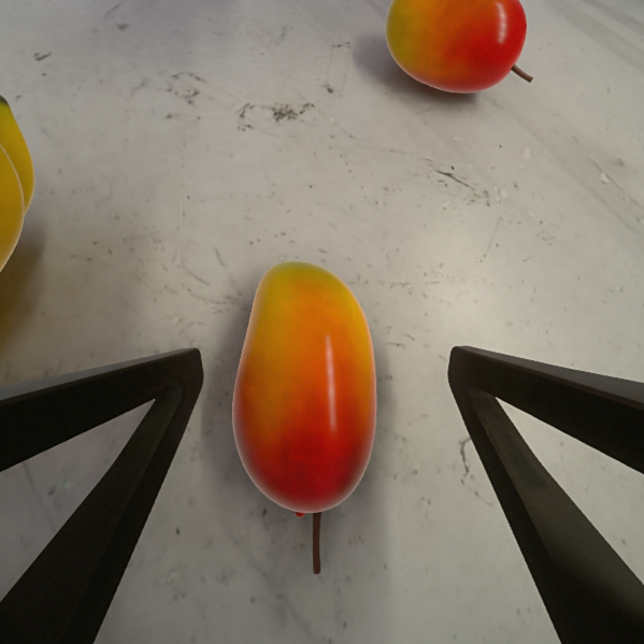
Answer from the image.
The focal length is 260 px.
Prompt: What's the depth to the red orange fake fruit at <478, 28>?
Response: About 131 millimeters

Prompt: Is the gripper more to the left than the red orange fake fruit at <478, 28> is?
Response: Yes

Prompt: Required end-effector translation to the point at <154, 14>?
Response: Left 125 millimeters, up 185 millimeters, forward 161 millimeters

